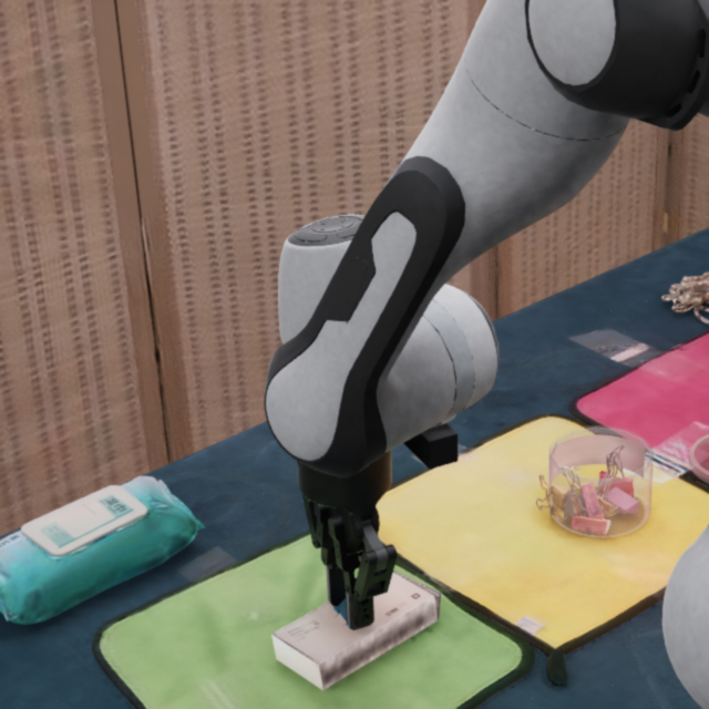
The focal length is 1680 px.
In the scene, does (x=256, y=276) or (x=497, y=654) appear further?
(x=256, y=276)

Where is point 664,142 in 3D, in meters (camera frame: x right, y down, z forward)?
(0.497, -0.341, 2.699)

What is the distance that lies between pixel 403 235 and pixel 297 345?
13.1 centimetres

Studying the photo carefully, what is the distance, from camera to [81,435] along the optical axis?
2.239m

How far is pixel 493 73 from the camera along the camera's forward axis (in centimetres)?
98.4

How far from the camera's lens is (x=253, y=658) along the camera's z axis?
4.574ft

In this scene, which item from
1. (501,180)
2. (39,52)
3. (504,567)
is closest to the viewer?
(501,180)

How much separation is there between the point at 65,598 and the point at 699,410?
0.677 m

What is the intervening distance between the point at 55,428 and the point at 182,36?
0.541 meters

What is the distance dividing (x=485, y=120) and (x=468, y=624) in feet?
1.838

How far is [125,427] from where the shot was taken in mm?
2270

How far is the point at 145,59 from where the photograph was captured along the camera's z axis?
6.776 feet

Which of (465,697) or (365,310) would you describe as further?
(465,697)

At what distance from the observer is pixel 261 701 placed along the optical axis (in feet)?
4.413

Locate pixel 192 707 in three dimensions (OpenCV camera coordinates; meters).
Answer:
(-0.130, 0.282, 1.343)

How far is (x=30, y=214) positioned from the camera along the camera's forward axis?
2073 mm

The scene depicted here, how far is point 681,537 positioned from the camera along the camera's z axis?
1521 mm
